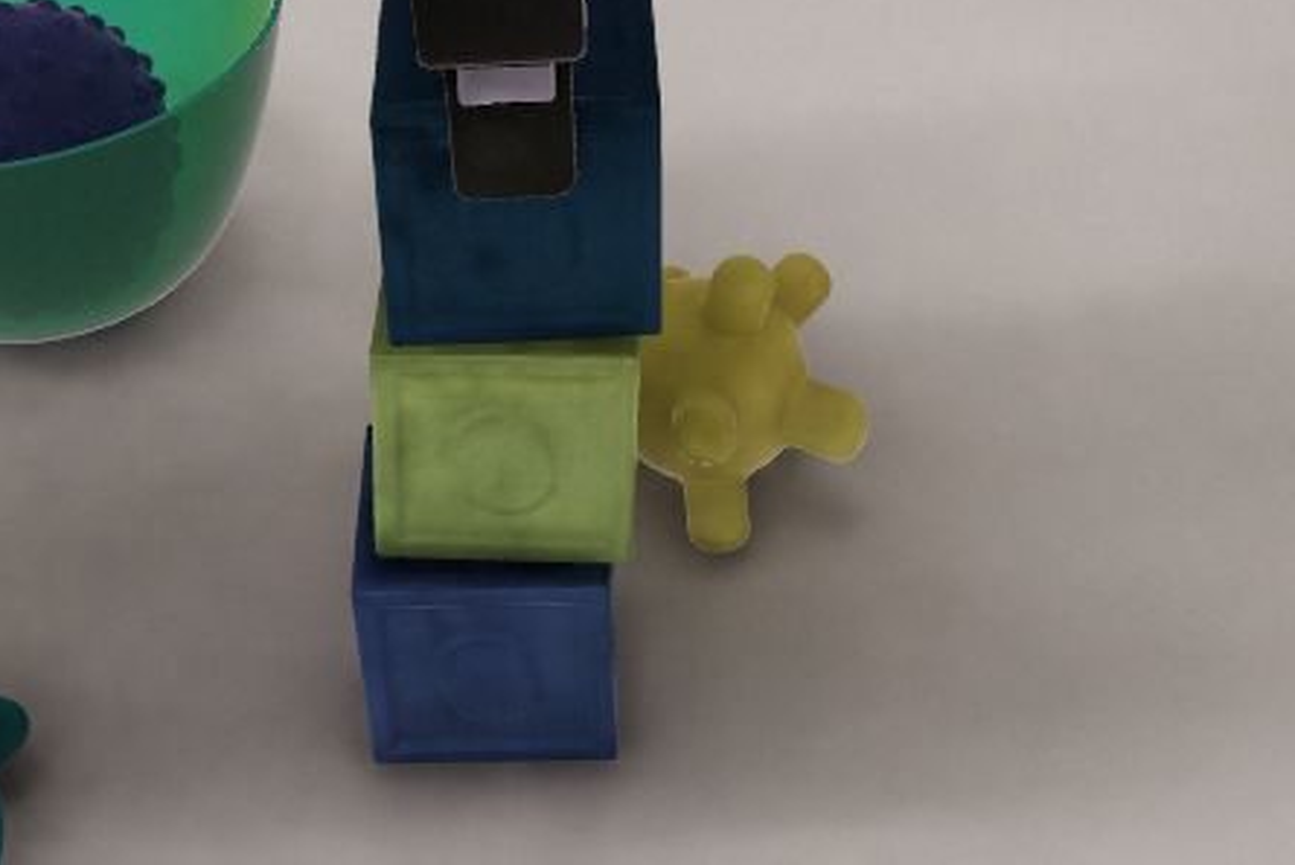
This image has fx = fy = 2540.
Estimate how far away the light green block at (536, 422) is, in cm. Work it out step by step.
Physical size ≈ 5.3 cm
Edges: (372, 416), (636, 426)
Apparent size = √((636 − 372)² + (426 − 416)²) = 264 px
Depth = focal length × physical size / apparent size = 2540 × 5.3 / 264 = 51.0 cm
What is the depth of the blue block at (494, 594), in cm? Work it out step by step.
Physical size ≈ 5.4 cm
Edges: (349, 594), (613, 594)
Apparent size = 613 − 349 = 264 px
Depth = focal length × physical size / apparent size = 2540 × 5.4 / 264 = 52.0 cm
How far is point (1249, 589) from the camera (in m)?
0.577
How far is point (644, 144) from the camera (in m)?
0.471
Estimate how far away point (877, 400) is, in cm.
64.0
